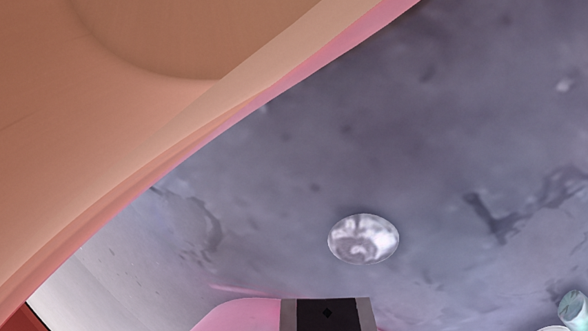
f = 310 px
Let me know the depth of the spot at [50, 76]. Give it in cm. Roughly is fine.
11

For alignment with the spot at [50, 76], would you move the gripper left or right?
left

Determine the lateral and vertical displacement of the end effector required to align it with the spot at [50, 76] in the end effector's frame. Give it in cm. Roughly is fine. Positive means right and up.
[-13, 8]

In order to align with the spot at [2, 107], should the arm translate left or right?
left

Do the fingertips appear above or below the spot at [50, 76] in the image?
below

